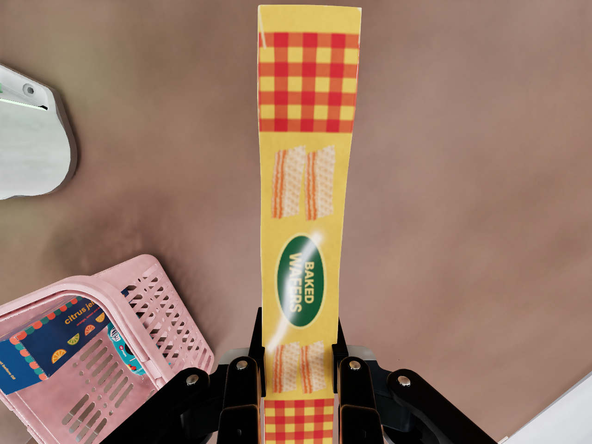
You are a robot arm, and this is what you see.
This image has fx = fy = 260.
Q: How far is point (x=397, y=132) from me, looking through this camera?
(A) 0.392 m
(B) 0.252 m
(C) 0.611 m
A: (A) 0.392 m
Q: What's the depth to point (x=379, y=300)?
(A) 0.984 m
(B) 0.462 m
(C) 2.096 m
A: (B) 0.462 m
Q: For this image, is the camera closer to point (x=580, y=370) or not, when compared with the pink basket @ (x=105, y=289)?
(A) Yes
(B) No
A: (B) No
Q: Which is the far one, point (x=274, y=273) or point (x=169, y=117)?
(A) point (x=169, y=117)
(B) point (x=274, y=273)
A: (A) point (x=169, y=117)
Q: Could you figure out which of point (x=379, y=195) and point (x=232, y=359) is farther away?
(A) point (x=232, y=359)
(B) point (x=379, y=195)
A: (B) point (x=379, y=195)
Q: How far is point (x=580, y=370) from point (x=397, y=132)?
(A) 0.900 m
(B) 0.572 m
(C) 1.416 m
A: (B) 0.572 m
